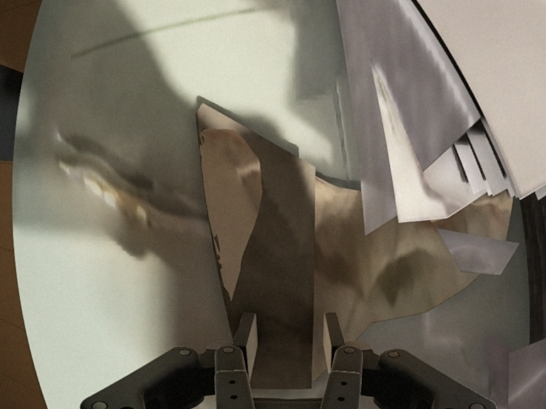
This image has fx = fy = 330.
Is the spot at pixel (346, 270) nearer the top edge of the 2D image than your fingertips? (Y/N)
Y

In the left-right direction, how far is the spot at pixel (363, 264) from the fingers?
1.6 in to the right

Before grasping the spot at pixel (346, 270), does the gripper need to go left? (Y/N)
N

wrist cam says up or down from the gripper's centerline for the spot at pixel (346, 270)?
up

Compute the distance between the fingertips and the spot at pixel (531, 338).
roughly 7.2 in

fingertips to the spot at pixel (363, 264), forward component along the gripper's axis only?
roughly 0.2 in

